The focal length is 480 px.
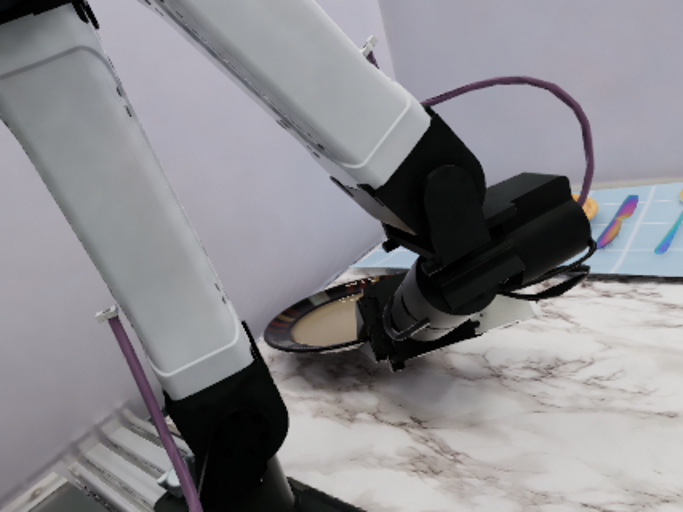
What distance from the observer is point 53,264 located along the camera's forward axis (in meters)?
0.493

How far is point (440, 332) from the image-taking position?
370 millimetres

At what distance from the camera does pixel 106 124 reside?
8.73 inches

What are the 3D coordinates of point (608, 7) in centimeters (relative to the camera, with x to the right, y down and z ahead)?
(38.7, -36.0, 76.4)

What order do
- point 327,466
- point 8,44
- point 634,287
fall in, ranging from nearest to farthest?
point 8,44 → point 327,466 → point 634,287

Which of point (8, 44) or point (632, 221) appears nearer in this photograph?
point (8, 44)

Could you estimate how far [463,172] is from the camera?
28.4cm

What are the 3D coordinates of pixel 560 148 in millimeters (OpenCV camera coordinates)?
(373, -182, 874)

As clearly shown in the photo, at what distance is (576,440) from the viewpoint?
362 mm

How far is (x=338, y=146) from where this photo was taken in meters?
0.265

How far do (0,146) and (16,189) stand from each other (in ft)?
0.142

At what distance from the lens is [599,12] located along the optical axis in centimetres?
77.3

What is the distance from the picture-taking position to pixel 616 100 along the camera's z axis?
0.802m

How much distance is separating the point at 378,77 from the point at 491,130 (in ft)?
2.389

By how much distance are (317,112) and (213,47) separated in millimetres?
60

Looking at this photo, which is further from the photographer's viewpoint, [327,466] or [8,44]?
[327,466]

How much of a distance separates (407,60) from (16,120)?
87.6cm

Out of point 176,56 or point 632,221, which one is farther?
point 632,221

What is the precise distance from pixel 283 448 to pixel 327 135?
30.1 centimetres

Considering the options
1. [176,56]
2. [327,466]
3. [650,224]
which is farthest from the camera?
[650,224]

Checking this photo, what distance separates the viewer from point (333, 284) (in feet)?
2.506

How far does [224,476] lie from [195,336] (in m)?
0.088

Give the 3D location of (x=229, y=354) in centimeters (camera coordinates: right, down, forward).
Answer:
(-6.5, 5.7, 26.2)
